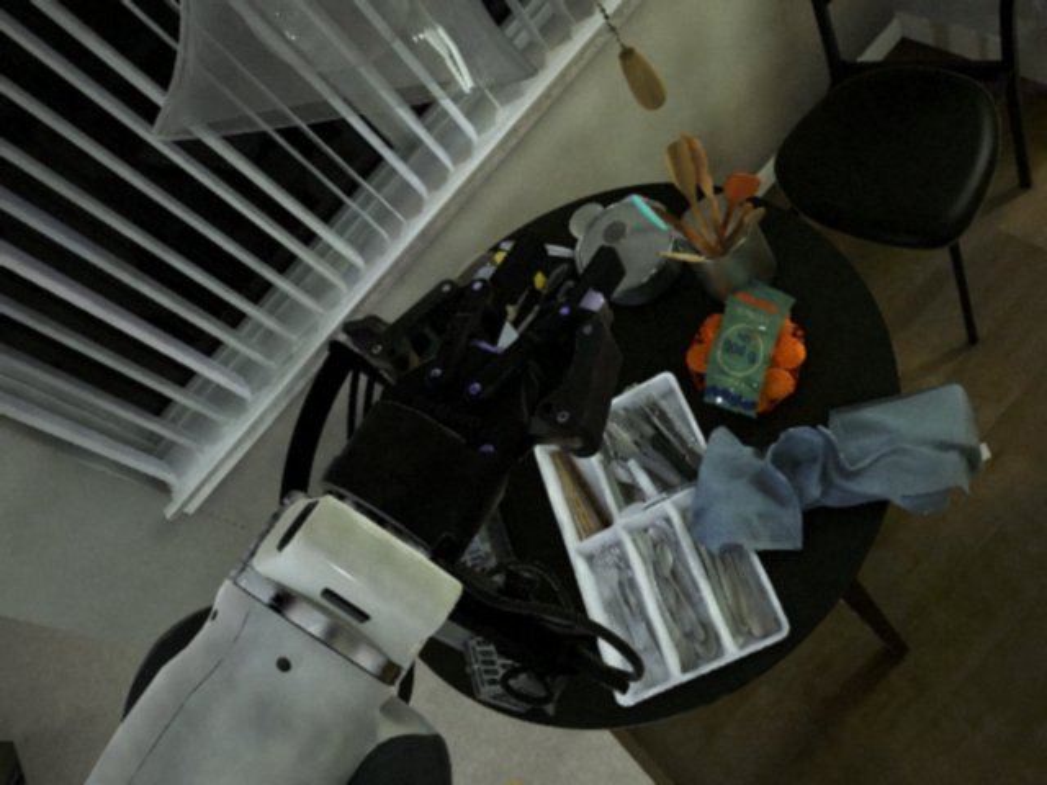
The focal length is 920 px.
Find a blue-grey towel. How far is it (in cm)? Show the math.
Location: (823, 470)
Edges: (692, 501), (986, 444)
Span in the image = √((986 - 692)² + (501 - 444)²) = 299 px
True span ≈ 46.0 cm
Depth = focal length · true span / span in the image = 920 · 46.0 / 299 = 141.5 cm
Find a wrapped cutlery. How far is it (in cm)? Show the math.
Location: (678, 434)
Edges: (631, 384), (702, 457)
Span in the image = √((702 - 631)² + (457 - 384)²) = 102 px
True span ≈ 18.4 cm
Depth = focal length · true span / span in the image = 920 · 18.4 / 102 = 166.0 cm
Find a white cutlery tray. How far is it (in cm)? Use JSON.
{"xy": [594, 602], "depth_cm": 153.5}
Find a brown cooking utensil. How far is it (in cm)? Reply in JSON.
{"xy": [704, 182], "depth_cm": 156.8}
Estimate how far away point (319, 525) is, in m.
0.331
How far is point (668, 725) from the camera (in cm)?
215.3
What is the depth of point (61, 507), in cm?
182.0
